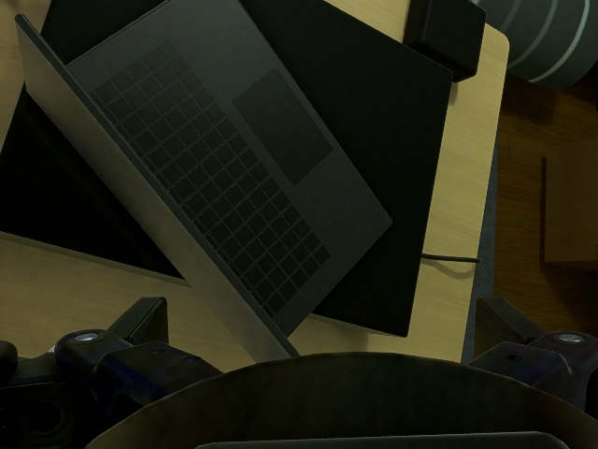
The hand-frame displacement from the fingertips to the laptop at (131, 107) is 16.3cm to the left, 8.2cm up and 40.3cm forward.
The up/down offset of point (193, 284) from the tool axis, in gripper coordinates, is 7.7cm down.
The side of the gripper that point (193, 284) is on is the left.
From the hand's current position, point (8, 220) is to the left.
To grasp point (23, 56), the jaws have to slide left.
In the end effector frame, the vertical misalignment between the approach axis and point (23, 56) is 10.5cm up.
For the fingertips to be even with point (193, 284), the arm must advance 36.1cm.
